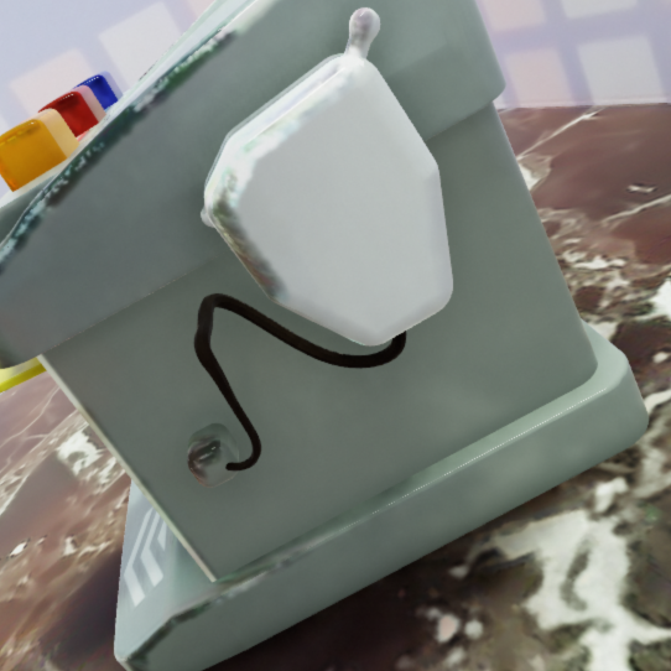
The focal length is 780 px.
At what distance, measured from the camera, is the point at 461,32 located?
0.180m

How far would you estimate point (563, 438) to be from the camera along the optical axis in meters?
0.225

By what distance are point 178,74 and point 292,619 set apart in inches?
6.19

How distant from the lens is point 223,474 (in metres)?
0.203

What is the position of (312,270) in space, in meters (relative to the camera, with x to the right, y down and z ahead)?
(-0.005, -0.013, 0.160)

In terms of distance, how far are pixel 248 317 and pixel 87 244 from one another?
1.63 inches

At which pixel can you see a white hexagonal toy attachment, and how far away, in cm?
[360,194], 15.7 cm

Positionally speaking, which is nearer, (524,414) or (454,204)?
(454,204)

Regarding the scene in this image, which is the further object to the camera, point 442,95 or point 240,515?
point 240,515

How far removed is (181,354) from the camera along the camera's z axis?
20.4cm

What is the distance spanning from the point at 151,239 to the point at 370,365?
0.061 meters

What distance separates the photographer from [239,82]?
17.5cm

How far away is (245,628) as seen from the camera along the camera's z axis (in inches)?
9.17

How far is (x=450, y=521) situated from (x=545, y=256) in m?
0.082

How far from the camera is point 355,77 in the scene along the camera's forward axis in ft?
0.488

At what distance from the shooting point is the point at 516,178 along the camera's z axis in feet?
0.666

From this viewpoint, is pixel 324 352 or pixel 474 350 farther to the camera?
pixel 474 350

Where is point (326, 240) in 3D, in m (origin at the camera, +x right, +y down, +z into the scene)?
(-0.002, -0.019, 0.159)
